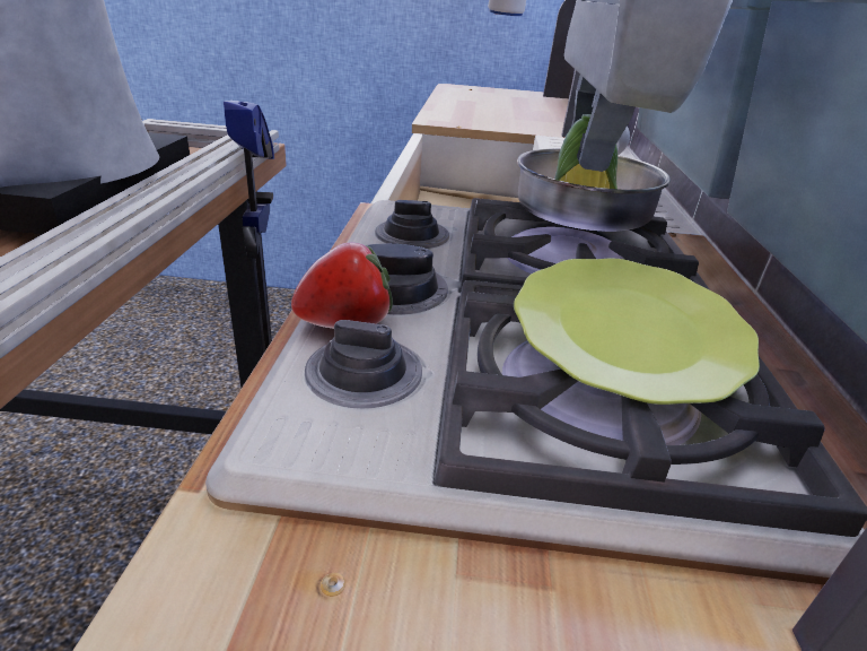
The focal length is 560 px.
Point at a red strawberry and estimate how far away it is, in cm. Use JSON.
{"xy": [330, 300], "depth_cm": 24.1}
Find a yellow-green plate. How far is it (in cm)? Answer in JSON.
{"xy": [677, 330], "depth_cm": 23.5}
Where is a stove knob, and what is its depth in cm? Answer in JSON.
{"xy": [420, 225], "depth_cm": 35.5}
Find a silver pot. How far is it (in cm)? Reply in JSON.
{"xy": [551, 196], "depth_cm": 34.0}
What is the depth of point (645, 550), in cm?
17.5
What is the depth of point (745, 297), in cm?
35.0
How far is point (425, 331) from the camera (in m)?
0.267
